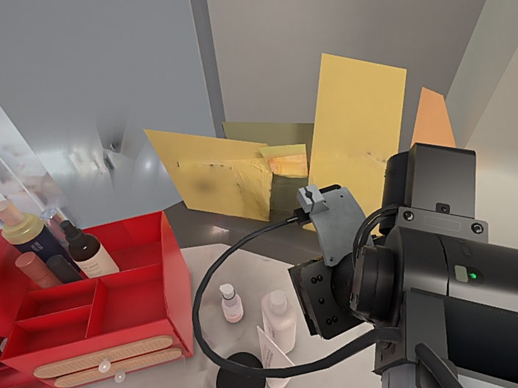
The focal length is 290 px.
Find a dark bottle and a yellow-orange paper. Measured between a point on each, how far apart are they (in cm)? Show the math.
Dark bottle: at (95, 259), depth ≈ 45.8 cm
Yellow-orange paper: at (289, 160), depth ≈ 83.1 cm
Offset across the image ≈ 37.0 cm
Depth offset = 83.1 - 45.8 = 37.3 cm
Total distance = √(offset across the image² + depth offset²) = √(37.0² + 37.3²) = 52.5 cm
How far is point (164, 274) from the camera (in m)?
0.452
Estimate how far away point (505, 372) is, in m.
0.110
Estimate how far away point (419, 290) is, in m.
0.115
